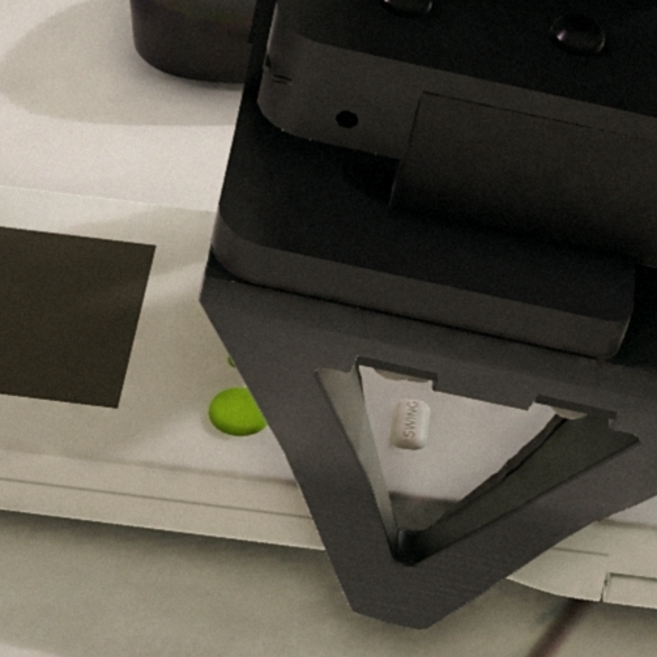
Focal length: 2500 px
Say the depth of point [451, 503]. [m] Answer in JSON. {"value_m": 0.339}
How far away does point [101, 487] sit from the point where this was shot, in m? Answer in JSON. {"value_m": 0.344}
Is point [647, 395] at a shallower depth than point [476, 474]? Answer in JSON. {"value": true}
the depth at point [132, 511], in m? Answer in JSON. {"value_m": 0.346}
